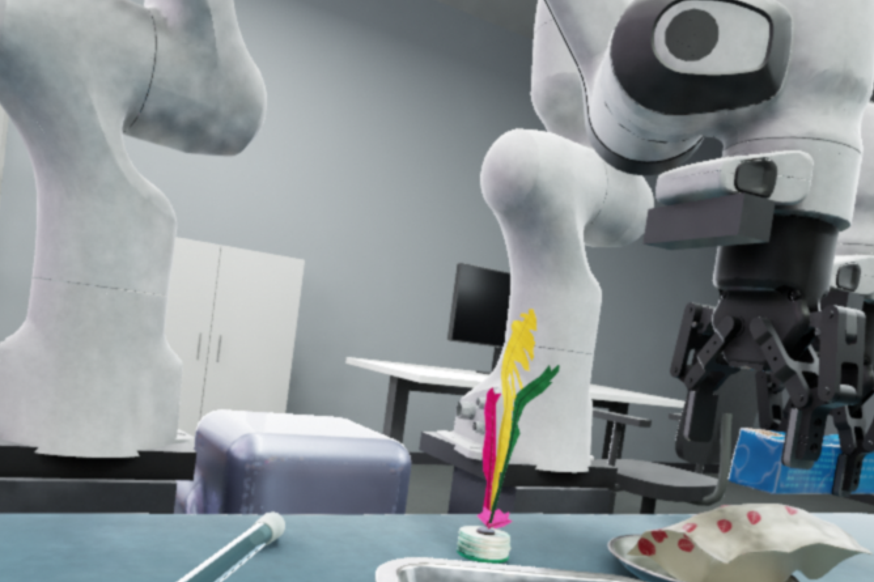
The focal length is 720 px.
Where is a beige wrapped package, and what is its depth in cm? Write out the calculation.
Position in the image: (794, 536)
Edge pixels: (630, 555), (856, 542)
Size in pixels = √((856 - 630)² + (555 - 542)²) = 226 px
Physical size ≈ 15.6 cm
Distance from the camera = focal length · physical size / size in pixels = 720 · 15.6 / 226 = 49.7 cm
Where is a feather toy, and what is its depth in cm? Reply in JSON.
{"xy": [476, 547], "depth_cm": 51.2}
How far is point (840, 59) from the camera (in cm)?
45.5
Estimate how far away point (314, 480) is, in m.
0.763
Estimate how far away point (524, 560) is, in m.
0.532
